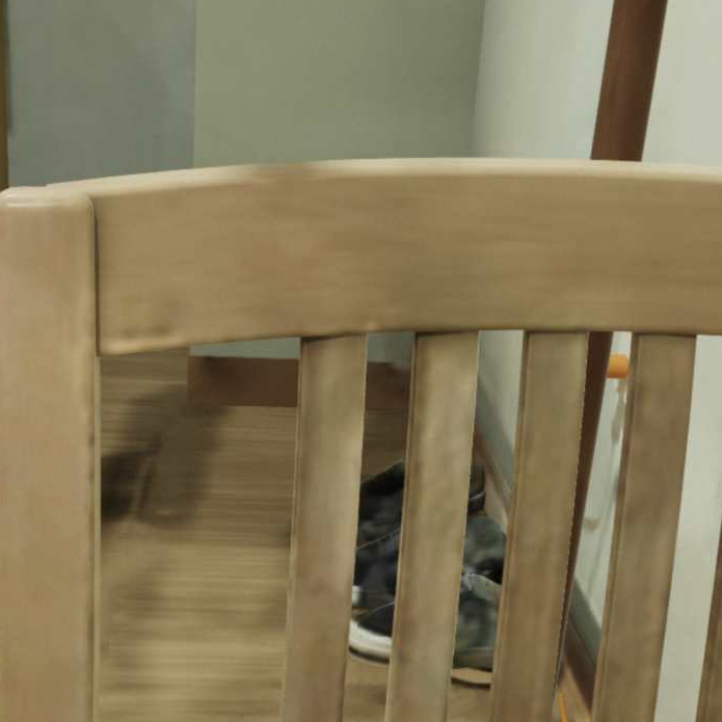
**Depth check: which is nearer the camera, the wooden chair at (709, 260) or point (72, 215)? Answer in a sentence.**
Of the wooden chair at (709, 260) and point (72, 215), nearest the camera position is point (72, 215).

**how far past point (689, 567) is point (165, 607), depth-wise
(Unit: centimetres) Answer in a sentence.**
Along the viewing axis, point (165, 607) lies beyond point (689, 567) by 49.8 centimeters.

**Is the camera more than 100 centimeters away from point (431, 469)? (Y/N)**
N

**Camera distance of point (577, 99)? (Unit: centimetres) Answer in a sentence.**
The estimated depth of point (577, 99) from the camera is 155.4 centimeters.

